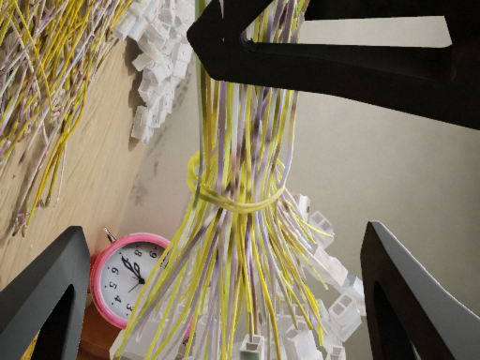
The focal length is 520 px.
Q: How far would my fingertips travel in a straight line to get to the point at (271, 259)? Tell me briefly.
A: About 49 mm.
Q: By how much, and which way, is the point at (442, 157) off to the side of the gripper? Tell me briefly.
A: 199 mm right.
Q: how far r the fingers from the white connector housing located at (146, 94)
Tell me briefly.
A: Estimated at 301 mm.
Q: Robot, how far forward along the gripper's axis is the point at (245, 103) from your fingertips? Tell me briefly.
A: Around 25 mm to go.
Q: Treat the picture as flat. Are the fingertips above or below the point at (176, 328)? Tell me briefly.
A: The fingertips appear above the point at (176, 328) in the picture.
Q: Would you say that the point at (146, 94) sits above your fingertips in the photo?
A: Yes.
